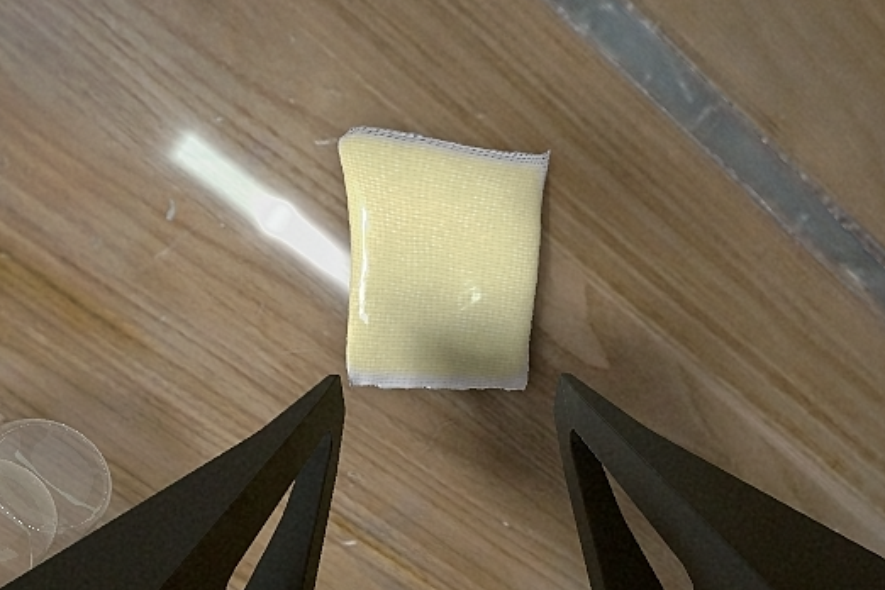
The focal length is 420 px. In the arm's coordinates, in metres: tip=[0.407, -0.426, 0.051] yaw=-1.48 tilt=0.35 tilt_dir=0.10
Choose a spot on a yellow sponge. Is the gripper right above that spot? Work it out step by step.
Yellow sponge: pixel (414, 299)
Spot straight below the gripper: (446, 340)
Offset right in the image ~ -0.011 m
Offset up in the image ~ 0.017 m
Image right, in the arm's axes = (cos(yaw), sin(yaw)) = (cos(-1.48), sin(-1.48)) = (0.091, -0.996)
Image up, in the arm's axes = (-sin(yaw), cos(yaw)) = (0.996, 0.091)
Move = offset right * image right + offset up * image up = -0.011 * (0.091, -0.996) + 0.017 * (0.996, 0.091) = (0.016, 0.013) m
Target = tip + move = (0.407, -0.426) + (0.016, 0.013) = (0.423, -0.413) m
Distance to move = sqrt(0.016**2 + 0.013**2) = 0.021 m
Lined up (within 0.02 m)? 0.021 >= 0.02, so no
